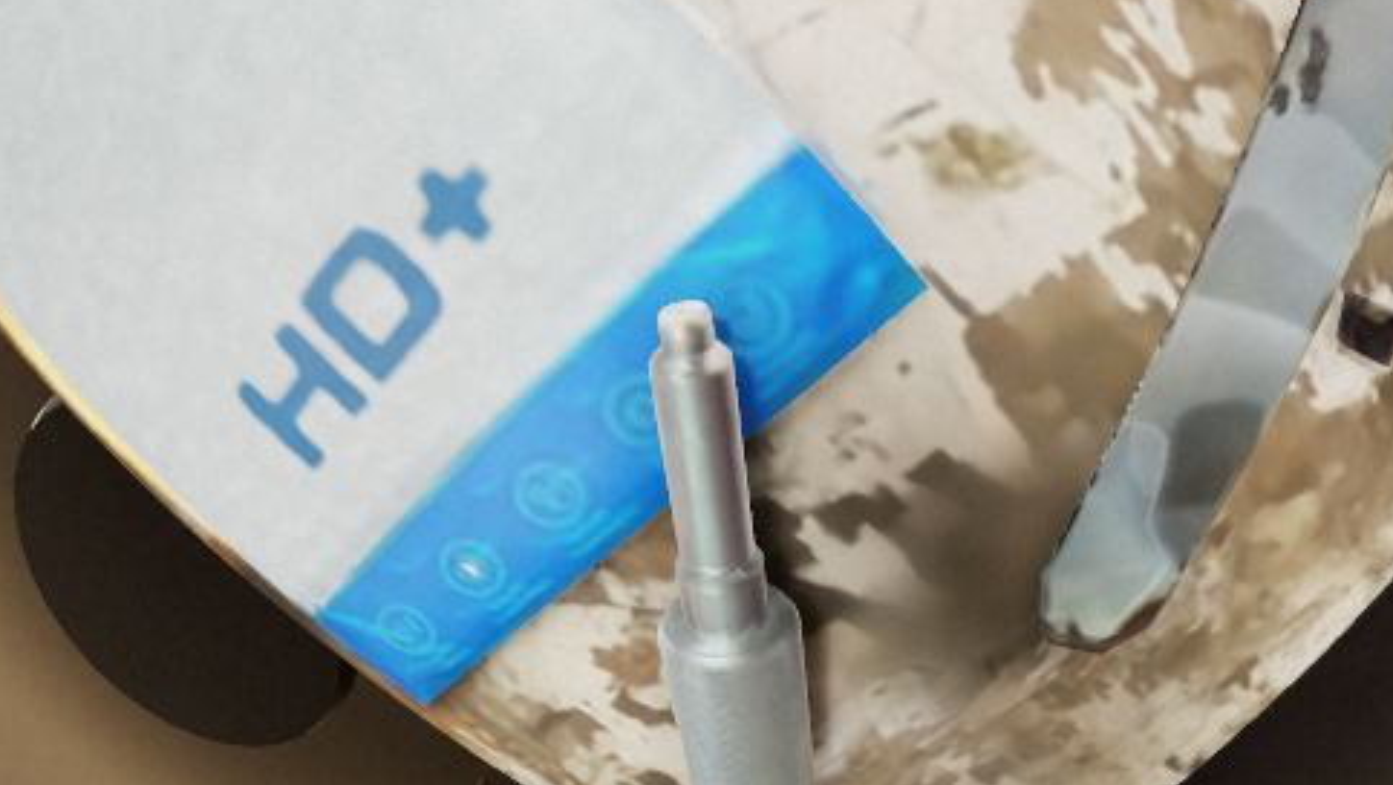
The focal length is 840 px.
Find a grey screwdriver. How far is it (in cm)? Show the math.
Position in the image: (745, 746)
Edge pixels: (658, 636), (801, 622)
Span in pixels = sqrt((801 - 658)^2 + (636 - 622)^2) = 144 px
Actual span ≈ 1.6 cm
Distance = focal length * actual span / span in pixels = 840 * 1.6 / 144 = 9.3 cm
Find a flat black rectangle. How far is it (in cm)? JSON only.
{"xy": [1348, 725], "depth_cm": 12.0}
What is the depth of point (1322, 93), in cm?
7.9
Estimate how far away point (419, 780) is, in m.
1.13
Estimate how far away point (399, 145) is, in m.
0.08
